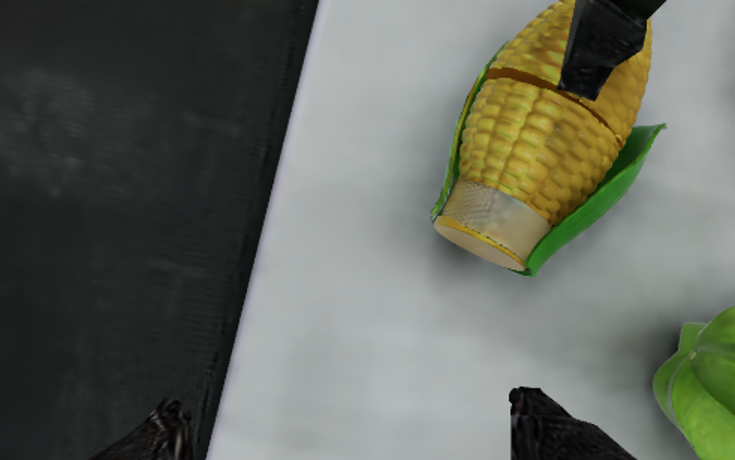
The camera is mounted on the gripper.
d_depth(point (657, 244), the yellow corn cob at (500, 216)): 4 centimeters
d_depth(point (211, 307), point (578, 438)): 12 centimeters
point (211, 307) to the yellow corn cob at (500, 216) dist: 9 centimeters
